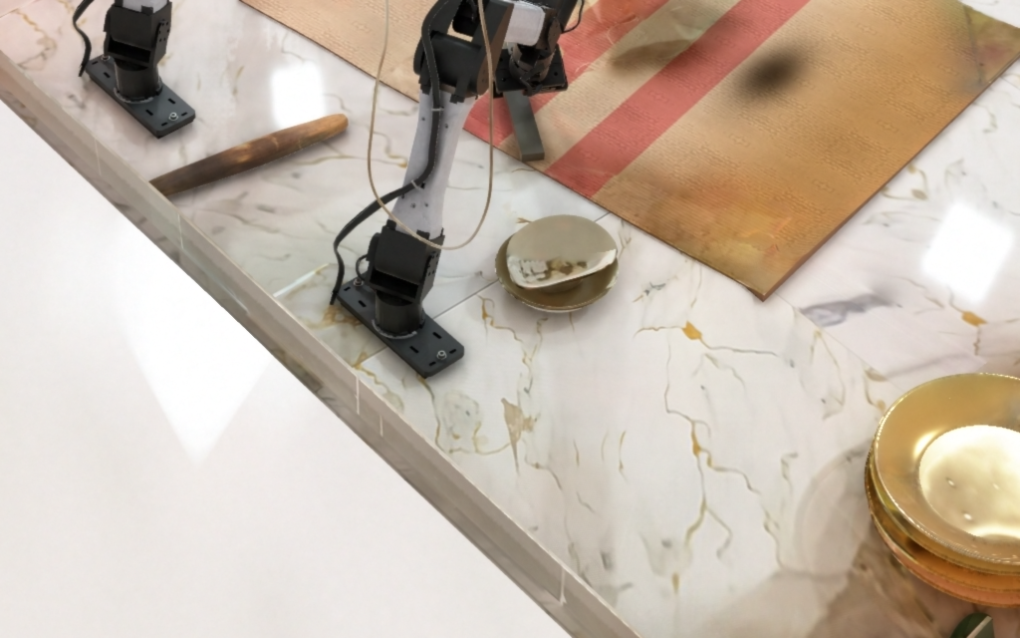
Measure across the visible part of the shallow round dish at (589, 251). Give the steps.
Physical size ≈ 10.7 cm
Edge pixels: (542, 218), (576, 285)
Size in pixels = √((576 − 542)² + (285 − 218)²) = 75 px
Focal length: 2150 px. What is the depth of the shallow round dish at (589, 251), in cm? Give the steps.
Distance = focal length × physical size ÷ size in pixels = 2150 × 10.7 ÷ 75 = 306.7 cm
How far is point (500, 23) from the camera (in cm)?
272.1
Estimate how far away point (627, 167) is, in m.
3.123
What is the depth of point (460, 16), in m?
2.772
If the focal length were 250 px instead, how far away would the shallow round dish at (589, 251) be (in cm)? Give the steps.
Distance = focal length × physical size ÷ size in pixels = 250 × 10.7 ÷ 75 = 35.7 cm
